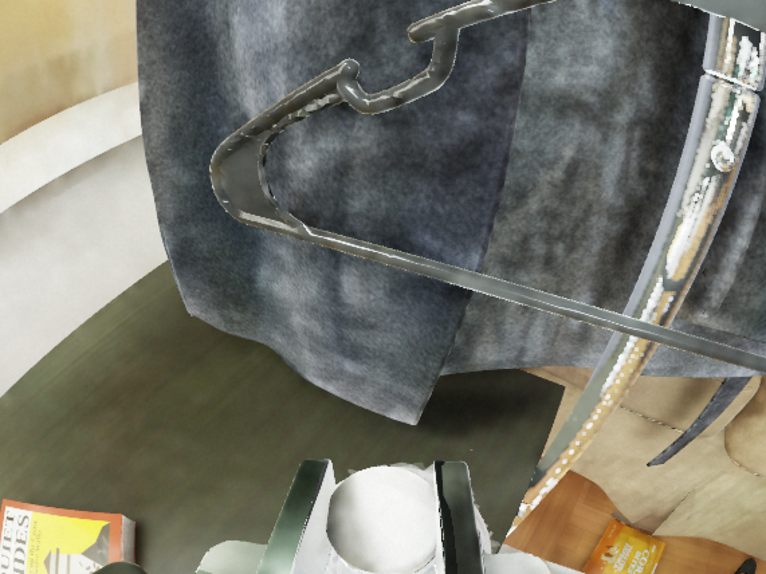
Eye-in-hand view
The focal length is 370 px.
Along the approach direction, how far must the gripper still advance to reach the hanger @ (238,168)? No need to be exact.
9 centimetres
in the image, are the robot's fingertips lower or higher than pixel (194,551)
Higher
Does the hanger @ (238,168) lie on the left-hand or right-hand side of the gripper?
Left
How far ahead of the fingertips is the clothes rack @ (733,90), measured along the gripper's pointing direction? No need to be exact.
2 centimetres
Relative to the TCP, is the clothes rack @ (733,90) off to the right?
Yes
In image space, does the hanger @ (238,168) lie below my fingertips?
No
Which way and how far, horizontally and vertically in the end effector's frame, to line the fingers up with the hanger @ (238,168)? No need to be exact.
Left 8 centimetres / up 9 centimetres
